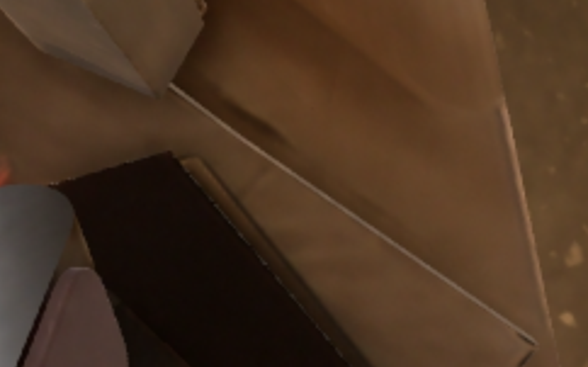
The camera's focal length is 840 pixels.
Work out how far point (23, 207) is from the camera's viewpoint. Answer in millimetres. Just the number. 129
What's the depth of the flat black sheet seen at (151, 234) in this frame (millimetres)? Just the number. 307
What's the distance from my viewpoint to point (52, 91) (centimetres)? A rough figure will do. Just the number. 32
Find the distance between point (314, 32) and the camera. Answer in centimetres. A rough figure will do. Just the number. 32
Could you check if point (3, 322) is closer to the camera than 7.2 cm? No.
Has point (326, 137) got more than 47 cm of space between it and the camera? No.
